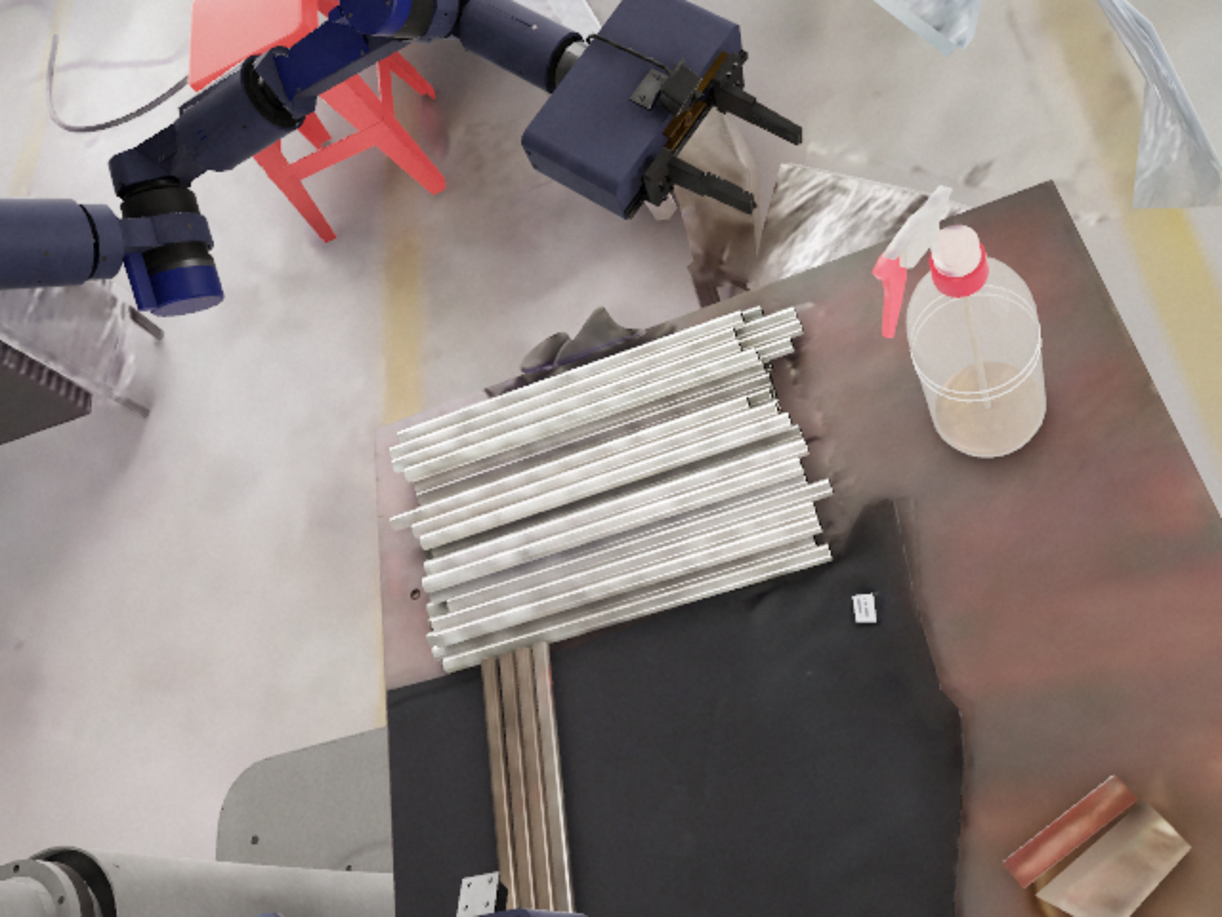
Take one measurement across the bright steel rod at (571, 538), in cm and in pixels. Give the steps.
Actual size ≈ 35.1 cm
Edge pixels: (423, 586), (801, 464)
Apparent size = √((801 − 423)² + (586 − 464)²) = 397 px
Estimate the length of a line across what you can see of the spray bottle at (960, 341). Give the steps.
Actual size ≈ 8.5 cm
Edge pixels: (910, 346), (1040, 335)
Apparent size = √((1040 − 910)² + (346 − 335)²) = 130 px
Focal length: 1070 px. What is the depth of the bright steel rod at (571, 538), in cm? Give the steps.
Distance from the camera = focal length × actual size ÷ apparent size = 1070 × 35.1 ÷ 397 = 94.6 cm
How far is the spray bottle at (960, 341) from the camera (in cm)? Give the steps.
Distance from the camera = focal length × actual size ÷ apparent size = 1070 × 8.5 ÷ 130 = 70.0 cm
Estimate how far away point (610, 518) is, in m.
0.913
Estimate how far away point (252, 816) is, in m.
1.429
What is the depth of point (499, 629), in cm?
93.4
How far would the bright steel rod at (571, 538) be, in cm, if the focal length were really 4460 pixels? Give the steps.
Distance from the camera = focal length × actual size ÷ apparent size = 4460 × 35.1 ÷ 397 = 394.3 cm
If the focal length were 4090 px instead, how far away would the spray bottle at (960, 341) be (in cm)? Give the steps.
Distance from the camera = focal length × actual size ÷ apparent size = 4090 × 8.5 ÷ 130 = 267.4 cm
